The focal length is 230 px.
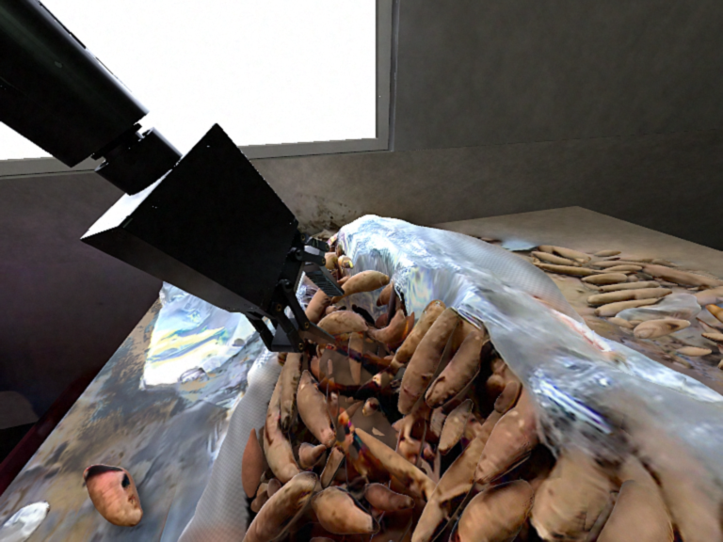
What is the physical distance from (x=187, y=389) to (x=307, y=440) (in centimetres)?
28.8

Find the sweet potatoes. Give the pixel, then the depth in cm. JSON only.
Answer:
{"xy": [616, 271], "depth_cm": 61.5}

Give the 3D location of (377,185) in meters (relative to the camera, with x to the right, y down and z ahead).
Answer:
(0.058, -0.317, 0.845)

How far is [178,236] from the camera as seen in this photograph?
119 mm

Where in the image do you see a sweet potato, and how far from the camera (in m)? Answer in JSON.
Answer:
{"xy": [338, 326], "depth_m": 0.297}

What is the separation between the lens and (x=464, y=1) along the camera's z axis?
62.2 centimetres

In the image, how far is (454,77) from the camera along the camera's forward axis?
0.713m

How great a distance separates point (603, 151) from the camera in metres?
0.975

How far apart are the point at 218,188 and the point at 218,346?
0.429 metres

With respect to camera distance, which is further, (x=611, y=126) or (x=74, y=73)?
(x=611, y=126)

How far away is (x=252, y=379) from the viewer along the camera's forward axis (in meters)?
0.313

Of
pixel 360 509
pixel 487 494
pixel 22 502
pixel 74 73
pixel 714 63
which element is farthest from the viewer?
pixel 714 63

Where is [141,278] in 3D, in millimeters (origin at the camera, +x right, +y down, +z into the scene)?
(-817, 30, 843)

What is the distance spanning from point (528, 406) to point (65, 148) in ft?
0.992

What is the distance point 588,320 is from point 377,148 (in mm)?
785

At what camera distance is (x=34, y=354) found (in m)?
0.914

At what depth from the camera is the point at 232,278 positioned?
14.6 cm

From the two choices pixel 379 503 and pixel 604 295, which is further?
pixel 604 295

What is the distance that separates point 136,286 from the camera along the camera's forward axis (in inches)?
33.64
